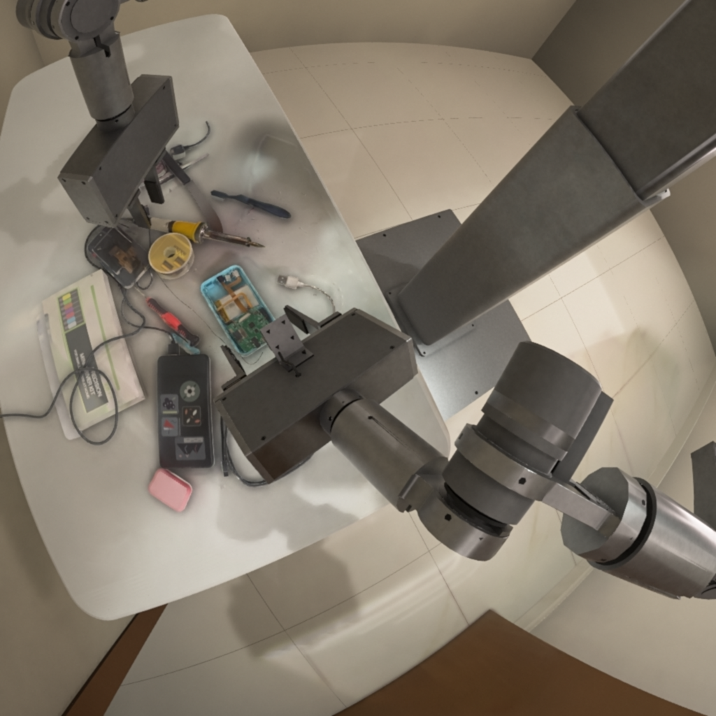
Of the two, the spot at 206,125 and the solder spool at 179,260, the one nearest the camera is the solder spool at 179,260.
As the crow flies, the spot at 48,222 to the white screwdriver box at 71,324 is 22.2 cm.
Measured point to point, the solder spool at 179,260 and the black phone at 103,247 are 13.3 cm apart.
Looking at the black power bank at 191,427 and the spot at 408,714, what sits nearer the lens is the black power bank at 191,427.
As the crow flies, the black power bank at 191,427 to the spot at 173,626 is 105.9 cm.
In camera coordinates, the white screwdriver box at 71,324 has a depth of 38.3 cm.
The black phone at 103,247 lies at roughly 42.7 cm from the camera.
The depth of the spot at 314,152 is 144.9 cm.
